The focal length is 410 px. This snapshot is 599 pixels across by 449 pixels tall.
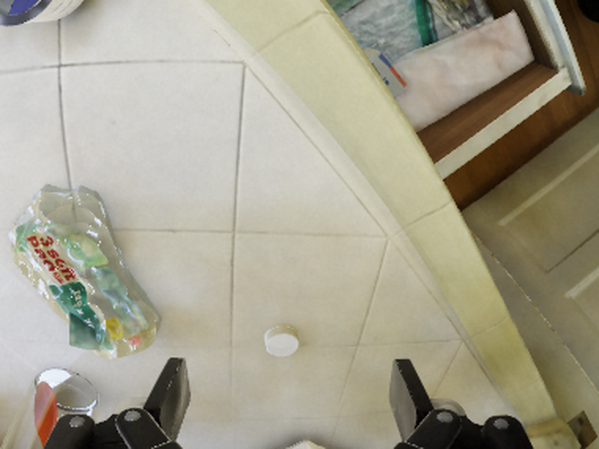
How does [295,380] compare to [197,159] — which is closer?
[197,159]

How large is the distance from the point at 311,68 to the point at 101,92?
0.120m

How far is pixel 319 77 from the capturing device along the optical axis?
222 mm

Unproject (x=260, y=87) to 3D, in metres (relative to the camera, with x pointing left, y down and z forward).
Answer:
(0.022, -0.078, 0.223)

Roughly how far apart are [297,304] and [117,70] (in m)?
0.205

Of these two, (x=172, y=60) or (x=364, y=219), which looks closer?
(x=172, y=60)

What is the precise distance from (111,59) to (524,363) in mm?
466

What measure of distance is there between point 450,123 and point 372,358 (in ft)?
0.852

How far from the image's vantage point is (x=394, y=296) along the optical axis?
313 millimetres

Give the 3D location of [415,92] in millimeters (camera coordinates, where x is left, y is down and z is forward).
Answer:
(-124, -145, 413)

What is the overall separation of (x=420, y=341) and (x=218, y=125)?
25.2 centimetres

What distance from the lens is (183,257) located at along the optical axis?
26.8cm

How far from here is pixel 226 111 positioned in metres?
0.226

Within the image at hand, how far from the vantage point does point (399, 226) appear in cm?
28.1

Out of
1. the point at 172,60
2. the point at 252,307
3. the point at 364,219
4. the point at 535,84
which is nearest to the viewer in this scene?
the point at 172,60

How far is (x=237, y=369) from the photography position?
1.075ft

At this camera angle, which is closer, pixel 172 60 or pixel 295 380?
pixel 172 60

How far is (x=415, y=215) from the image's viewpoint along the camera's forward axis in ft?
0.904

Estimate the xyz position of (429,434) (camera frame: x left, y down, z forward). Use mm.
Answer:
(-39, 61, 105)

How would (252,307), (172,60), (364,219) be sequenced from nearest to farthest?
(172,60) < (364,219) < (252,307)

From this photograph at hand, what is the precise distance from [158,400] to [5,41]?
0.218 m

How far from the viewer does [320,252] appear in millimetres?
283

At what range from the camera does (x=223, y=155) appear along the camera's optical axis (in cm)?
23.9
